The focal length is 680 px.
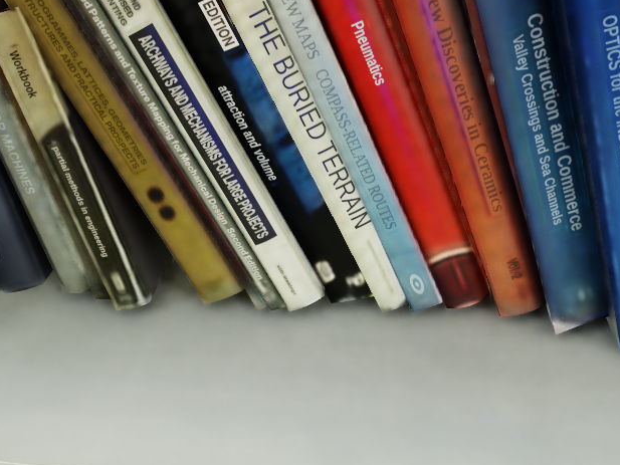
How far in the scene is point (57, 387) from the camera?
1.239ft

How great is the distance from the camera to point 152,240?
44.9 cm

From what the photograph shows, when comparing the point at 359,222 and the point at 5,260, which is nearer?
the point at 359,222

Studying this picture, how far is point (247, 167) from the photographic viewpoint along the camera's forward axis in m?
0.382

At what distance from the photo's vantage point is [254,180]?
0.386 metres

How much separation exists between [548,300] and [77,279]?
0.288 m

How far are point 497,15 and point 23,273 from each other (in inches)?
12.99

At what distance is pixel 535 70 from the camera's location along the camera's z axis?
338 mm

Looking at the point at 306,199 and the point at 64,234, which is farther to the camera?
the point at 64,234

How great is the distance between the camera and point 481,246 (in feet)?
1.309

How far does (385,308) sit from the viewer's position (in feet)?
1.402

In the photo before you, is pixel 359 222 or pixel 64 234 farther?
pixel 64 234

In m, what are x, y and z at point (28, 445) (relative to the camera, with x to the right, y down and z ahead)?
(-0.142, 0.107, 0.343)

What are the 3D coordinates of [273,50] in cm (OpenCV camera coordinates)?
(-1.9, -9.3, 34.6)

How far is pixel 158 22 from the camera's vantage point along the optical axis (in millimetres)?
341

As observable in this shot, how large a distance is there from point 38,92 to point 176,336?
163mm

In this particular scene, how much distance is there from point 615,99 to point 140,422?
0.281 metres

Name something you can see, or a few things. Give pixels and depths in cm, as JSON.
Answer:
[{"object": "dark grey book", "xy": [173, 137], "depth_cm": 37.0}, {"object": "mustard brown book", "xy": [117, 130], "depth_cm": 37.5}, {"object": "blue book", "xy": [557, 210], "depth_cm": 37.4}, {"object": "ivory paperback", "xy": [314, 130], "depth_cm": 36.8}, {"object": "pale blue paperback", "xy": [375, 194], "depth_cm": 38.9}]
